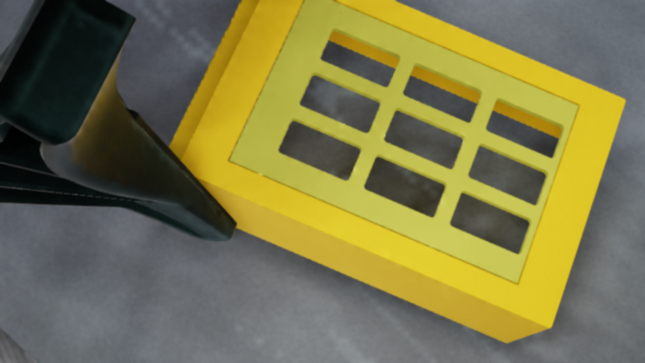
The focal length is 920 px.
Is the point at (x=594, y=61) further back in the scene than the point at (x=357, y=274)?
yes
I want to know how far the yellow toy block seen at (x=433, y=255) is from the camera.
I'd say 0.215 meters.
i need the depth for the point at (x=589, y=356)
Looks like 0.251 meters.
In this image, is the point at (x=59, y=35) over 0.29 meters away from the camera?
no
ok so the point at (x=369, y=302) and the point at (x=161, y=193), which one is further away from the camera in this shot
Probably the point at (x=369, y=302).
What is the depth value of the point at (x=343, y=27)?
Roughly 0.229 meters.
Could you tell me how far apart the point at (x=589, y=356) and the point at (x=59, y=35) really are?
~0.178 meters
